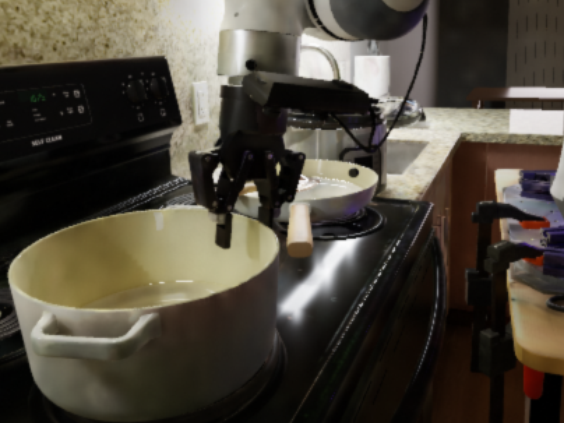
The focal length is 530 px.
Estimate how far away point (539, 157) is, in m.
1.969
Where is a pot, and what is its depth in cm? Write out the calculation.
Pixel: (197, 313)
Edges: (24, 339), (277, 289)
Apparent size = sqrt((277 - 24)^2 + (339 - 289)^2) = 258 px
Real size: about 20.3 cm
Depth = focal length * real size / apparent size = 530 * 20.3 / 258 = 41.7 cm
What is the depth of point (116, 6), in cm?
115.9
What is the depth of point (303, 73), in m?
2.022
